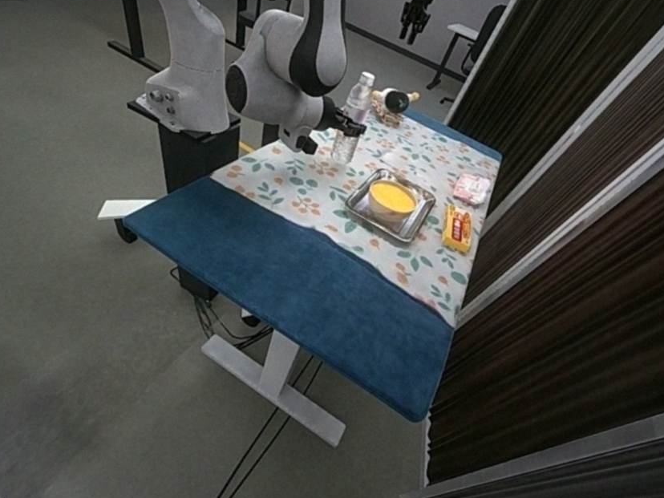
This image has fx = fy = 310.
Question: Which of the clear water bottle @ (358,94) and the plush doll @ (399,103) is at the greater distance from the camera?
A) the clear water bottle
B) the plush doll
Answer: B

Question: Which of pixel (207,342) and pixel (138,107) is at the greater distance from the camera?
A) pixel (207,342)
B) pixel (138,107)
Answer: A

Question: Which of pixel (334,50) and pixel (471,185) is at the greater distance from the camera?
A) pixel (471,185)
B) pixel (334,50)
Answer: A

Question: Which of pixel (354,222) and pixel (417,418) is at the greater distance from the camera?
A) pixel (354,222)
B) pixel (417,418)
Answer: A

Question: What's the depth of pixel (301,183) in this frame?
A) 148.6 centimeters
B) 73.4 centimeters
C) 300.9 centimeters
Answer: B

